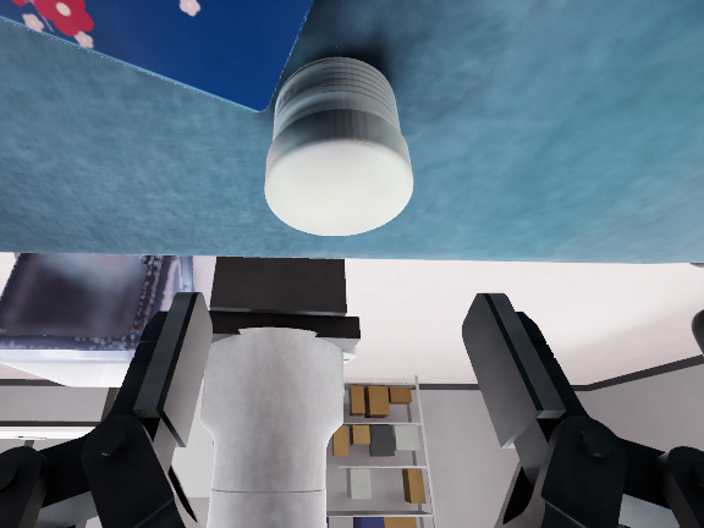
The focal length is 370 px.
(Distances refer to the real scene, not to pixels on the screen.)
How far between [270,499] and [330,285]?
0.661ft

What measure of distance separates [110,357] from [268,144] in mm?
376

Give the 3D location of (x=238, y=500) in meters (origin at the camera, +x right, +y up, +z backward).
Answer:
(-0.097, -0.199, -0.300)

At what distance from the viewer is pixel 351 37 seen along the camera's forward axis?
0.435 ft

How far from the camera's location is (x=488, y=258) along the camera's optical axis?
288 mm

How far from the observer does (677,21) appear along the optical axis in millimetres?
141

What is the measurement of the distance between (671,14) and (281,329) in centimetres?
31.8

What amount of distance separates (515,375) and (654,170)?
182 millimetres

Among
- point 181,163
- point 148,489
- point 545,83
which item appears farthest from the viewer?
point 181,163

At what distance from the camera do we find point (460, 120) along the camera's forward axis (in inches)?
6.70

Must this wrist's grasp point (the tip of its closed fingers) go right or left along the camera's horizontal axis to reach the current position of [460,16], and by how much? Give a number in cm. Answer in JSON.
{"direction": "right", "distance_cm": 4.1}

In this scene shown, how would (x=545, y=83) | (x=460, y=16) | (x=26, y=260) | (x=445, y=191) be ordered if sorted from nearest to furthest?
(x=460, y=16)
(x=545, y=83)
(x=445, y=191)
(x=26, y=260)

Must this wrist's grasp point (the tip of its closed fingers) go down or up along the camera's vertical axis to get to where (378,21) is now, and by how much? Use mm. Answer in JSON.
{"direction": "up", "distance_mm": 95}

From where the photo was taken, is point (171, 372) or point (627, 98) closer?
point (171, 372)

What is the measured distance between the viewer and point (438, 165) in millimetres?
195

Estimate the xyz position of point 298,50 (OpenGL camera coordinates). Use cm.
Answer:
(-2.1, 7.9, -13.5)

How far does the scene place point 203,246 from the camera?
0.249 m

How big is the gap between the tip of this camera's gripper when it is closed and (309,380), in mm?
263

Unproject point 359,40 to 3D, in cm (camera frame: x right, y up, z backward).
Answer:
(0.2, 8.1, -13.4)

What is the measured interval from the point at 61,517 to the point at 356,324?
0.324 m

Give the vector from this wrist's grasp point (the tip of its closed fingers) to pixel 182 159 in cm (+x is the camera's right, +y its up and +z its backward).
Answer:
(-8.1, 6.4, -5.7)

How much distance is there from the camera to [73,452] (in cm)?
7.2

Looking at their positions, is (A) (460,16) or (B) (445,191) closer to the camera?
(A) (460,16)

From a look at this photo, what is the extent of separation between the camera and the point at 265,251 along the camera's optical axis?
259mm

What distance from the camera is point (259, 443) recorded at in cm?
31.9

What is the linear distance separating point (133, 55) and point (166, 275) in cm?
42.3

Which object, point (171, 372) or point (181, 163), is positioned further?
point (181, 163)
